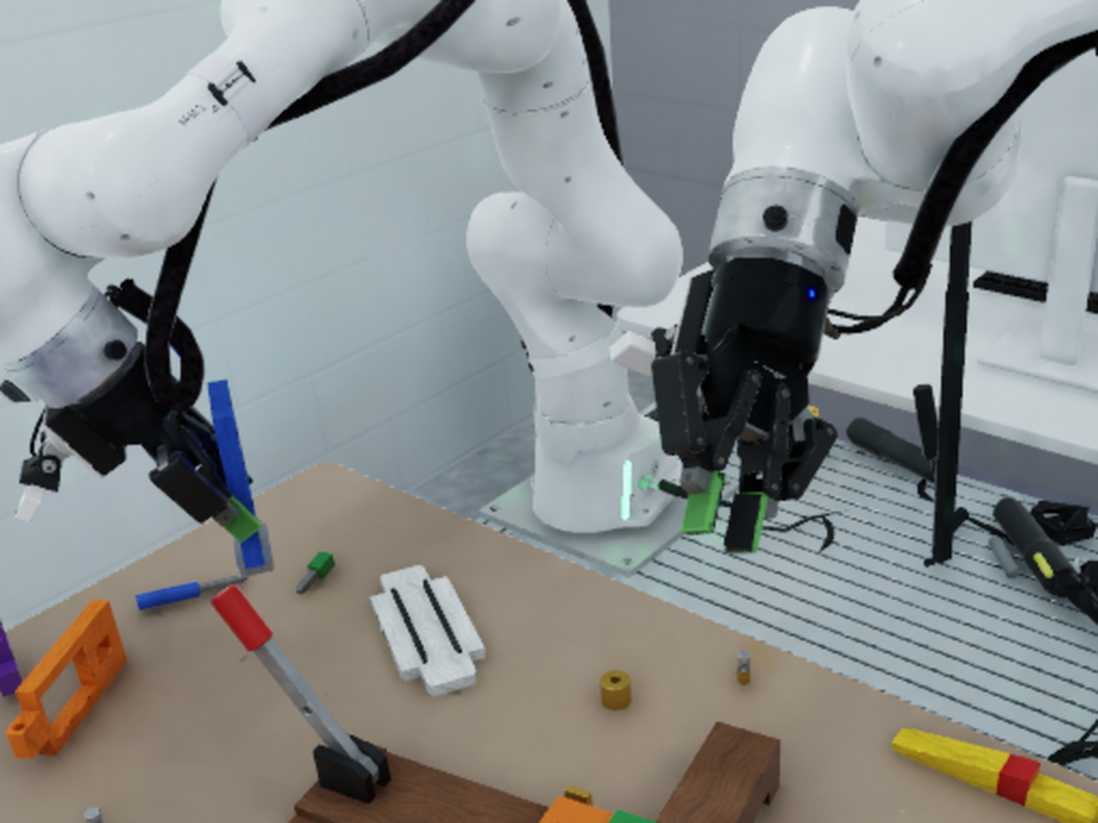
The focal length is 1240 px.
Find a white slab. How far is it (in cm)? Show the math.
Position in the image: (439, 656)
Edges: (389, 646), (466, 613)
Apparent size = √((466 − 389)² + (646 − 613)²) = 84 px
Actual size ≈ 7.7 cm
Distance = focal length × actual size ÷ apparent size = 1240 × 7.7 ÷ 84 = 113.7 cm
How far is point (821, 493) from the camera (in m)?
1.582
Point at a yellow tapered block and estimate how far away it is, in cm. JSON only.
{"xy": [1019, 783], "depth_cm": 92.1}
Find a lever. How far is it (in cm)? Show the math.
Position in the image: (230, 598)
Edges: (221, 591), (352, 758)
Apparent size = √((352 − 221)² + (758 − 591)²) = 212 px
Actual size ≈ 15.7 cm
Distance = focal length × actual size ÷ apparent size = 1240 × 15.7 ÷ 212 = 91.8 cm
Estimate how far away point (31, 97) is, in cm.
211.2
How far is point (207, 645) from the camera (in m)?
1.143
